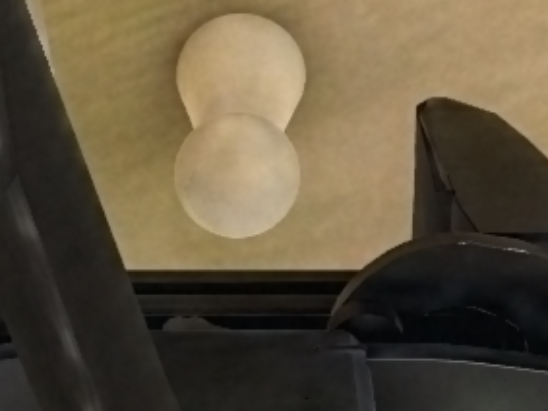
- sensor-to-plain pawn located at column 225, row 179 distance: 212 millimetres
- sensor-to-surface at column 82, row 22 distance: 263 millimetres
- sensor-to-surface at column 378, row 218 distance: 281 millimetres
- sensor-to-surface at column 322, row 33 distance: 265 millimetres
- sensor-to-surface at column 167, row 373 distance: 134 millimetres
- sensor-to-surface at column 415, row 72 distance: 268 millimetres
